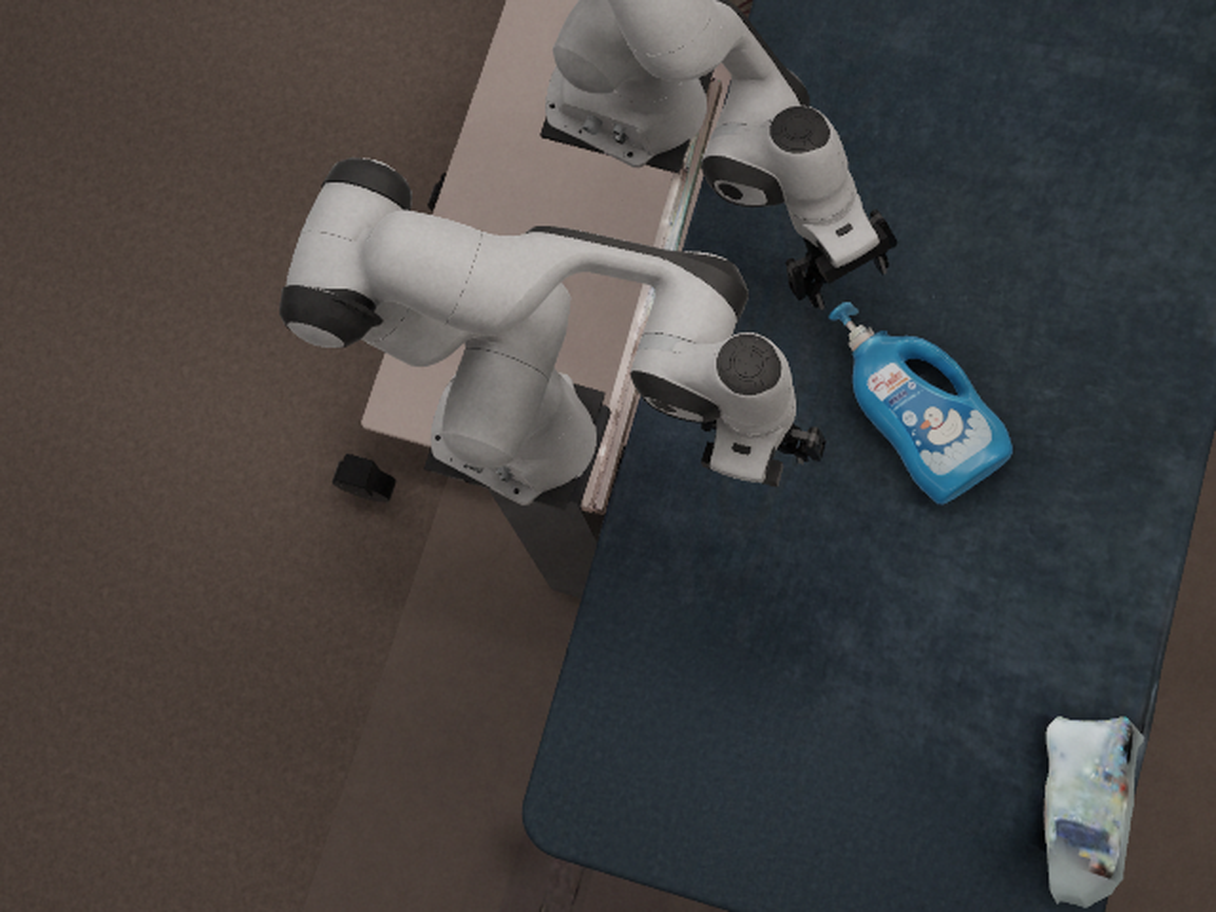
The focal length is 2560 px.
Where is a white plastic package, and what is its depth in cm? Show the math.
Pixel: (1078, 757)
Endpoints: (1087, 905), (1095, 722)
Size in the image = √((1095 - 1087)² + (905 - 722)²) = 183 px
True size ≈ 22.9 cm
Depth = focal length × true size / size in the image = 2560 × 22.9 / 183 = 320.3 cm
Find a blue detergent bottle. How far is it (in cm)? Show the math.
Pixel: (966, 445)
Endpoints: (848, 302), (980, 481)
Size in the image = √((980 - 848)² + (481 - 302)²) = 222 px
True size ≈ 30.8 cm
Depth = focal length × true size / size in the image = 2560 × 30.8 / 222 = 355.2 cm
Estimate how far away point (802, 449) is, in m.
3.041
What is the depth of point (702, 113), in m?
3.534
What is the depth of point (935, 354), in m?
3.365
